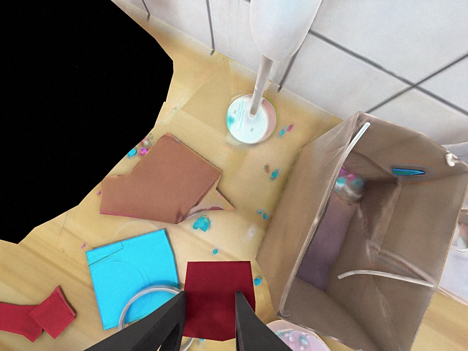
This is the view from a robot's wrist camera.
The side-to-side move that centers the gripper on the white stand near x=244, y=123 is 0.026 meters right.
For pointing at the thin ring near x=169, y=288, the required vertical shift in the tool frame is down.
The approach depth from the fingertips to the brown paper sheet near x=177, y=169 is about 0.121 meters.
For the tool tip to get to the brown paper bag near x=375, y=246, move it 0.139 meters right, 0.006 meters up and 0.056 meters forward.
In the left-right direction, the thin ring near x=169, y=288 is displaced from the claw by 0.059 meters left.
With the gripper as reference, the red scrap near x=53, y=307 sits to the left.
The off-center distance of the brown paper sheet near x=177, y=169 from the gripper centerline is 0.056 meters left.
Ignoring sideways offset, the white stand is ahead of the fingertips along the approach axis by 0.128 meters.
